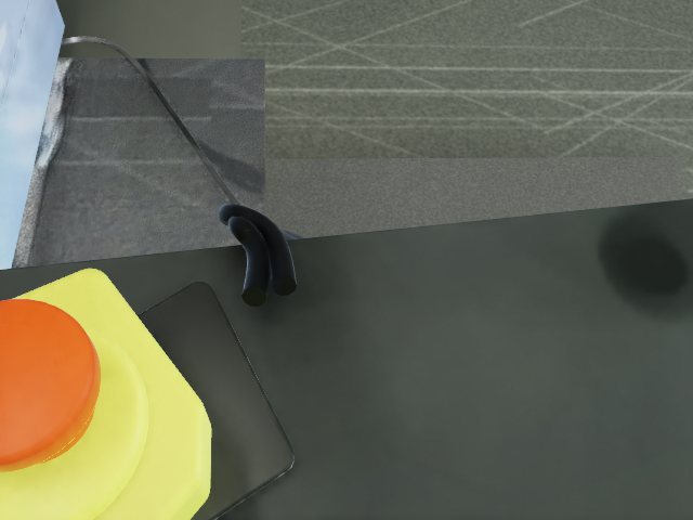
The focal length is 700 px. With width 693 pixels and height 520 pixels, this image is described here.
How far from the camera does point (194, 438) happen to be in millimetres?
189

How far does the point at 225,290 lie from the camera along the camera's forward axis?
0.28m

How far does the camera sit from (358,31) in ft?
4.88

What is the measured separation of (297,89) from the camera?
1.40 metres

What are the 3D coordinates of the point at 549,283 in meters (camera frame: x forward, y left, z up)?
(0.292, -0.084, -0.010)

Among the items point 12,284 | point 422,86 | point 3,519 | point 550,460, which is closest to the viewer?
point 3,519

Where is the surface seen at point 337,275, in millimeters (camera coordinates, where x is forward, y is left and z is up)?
(288, 4, -6)

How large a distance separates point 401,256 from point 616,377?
9.7 centimetres

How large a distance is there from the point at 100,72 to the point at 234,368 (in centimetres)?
127.5

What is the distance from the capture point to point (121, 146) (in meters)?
1.30

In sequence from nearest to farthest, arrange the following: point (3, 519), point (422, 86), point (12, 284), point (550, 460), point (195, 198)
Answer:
point (3, 519), point (550, 460), point (12, 284), point (195, 198), point (422, 86)

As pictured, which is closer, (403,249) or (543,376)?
(543,376)

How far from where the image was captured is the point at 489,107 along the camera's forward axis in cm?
141.5

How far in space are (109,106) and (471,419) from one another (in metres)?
1.24

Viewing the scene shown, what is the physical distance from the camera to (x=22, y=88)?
115.0 centimetres

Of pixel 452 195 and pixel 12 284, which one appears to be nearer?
pixel 12 284

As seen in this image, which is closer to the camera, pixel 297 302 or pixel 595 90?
pixel 297 302

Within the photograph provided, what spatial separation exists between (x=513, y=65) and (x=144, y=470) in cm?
143.0

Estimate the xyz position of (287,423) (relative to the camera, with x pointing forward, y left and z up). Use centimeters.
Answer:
(25.8, 2.2, -6.0)

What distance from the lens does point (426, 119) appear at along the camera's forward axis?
54.68 inches

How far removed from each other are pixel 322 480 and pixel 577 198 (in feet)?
3.83

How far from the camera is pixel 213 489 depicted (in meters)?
0.24

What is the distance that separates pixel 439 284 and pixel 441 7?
138.5 centimetres
